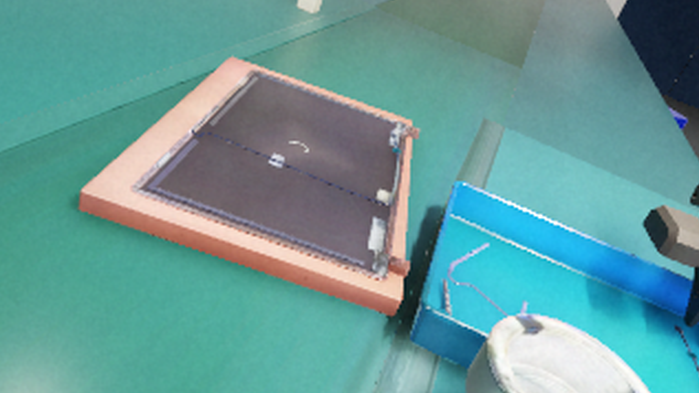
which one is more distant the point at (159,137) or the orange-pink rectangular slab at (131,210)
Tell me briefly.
Looks like the point at (159,137).
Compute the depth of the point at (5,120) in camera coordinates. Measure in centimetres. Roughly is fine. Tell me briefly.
That's 54 cm.
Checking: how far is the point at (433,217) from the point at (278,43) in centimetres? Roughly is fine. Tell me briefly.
Estimated: 49 cm.
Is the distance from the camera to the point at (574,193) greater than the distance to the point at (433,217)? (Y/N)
Y
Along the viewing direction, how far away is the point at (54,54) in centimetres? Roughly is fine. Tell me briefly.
I'd estimate 68 cm.
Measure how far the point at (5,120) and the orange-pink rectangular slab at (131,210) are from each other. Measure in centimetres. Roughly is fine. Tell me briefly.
roughly 18 cm
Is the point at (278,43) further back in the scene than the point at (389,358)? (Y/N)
Y
